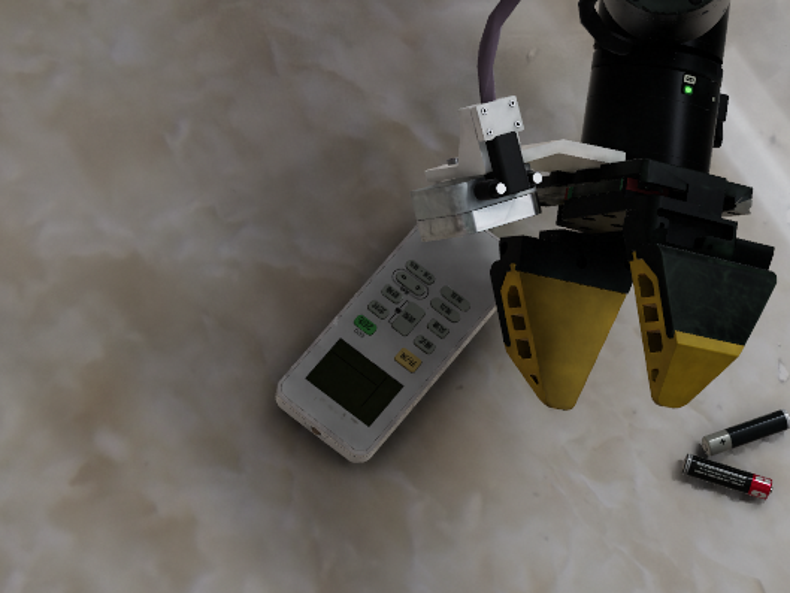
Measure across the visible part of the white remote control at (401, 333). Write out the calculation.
Real span ≈ 5.5 cm
Edges: (355, 294), (444, 370)
Span in the image = √((444 - 355)² + (370 - 294)²) = 117 px
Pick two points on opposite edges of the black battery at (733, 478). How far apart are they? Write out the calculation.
Real span ≈ 4.3 cm
Edges: (683, 463), (771, 490)
Span in the image = √((771 - 683)² + (490 - 463)²) = 92 px
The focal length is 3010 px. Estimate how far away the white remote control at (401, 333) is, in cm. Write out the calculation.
Depth = focal length × real span / span in the image = 3010 × 5.5 / 117 = 141.5 cm
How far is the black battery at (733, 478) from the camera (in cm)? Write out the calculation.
Depth = focal length × real span / span in the image = 3010 × 4.3 / 92 = 140.7 cm
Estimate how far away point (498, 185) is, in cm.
122.5
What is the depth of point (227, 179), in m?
1.427
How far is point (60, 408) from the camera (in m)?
1.371
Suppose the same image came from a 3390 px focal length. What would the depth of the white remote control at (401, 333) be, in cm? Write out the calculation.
Depth = focal length × real span / span in the image = 3390 × 5.5 / 117 = 159.4 cm
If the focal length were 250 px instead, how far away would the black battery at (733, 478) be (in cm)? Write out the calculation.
Depth = focal length × real span / span in the image = 250 × 4.3 / 92 = 11.7 cm
